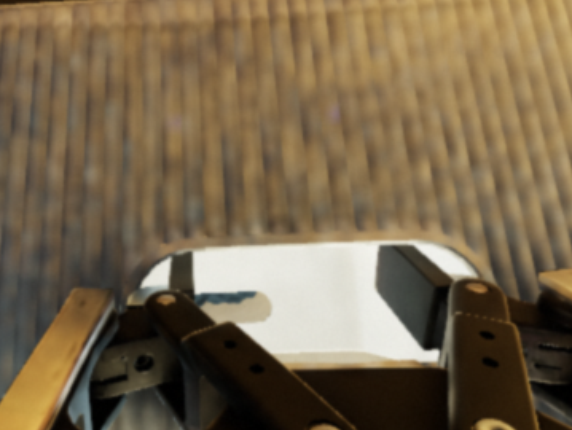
If you measured straight from pixel <415, 277> to pixel <82, 344> with a ruler, what would you get? Spell it out. Answer: ninety-nine millimetres
What's the distance to pixel <454, 228> from the camera position? Spell it out. Answer: one hundred fifty-five millimetres
Can you tell me whether pixel <82, 344> or pixel <415, 277> is closer to the camera? Answer: pixel <82, 344>
distance from camera to pixel <360, 400>? Spell it out. Answer: ninety-two millimetres
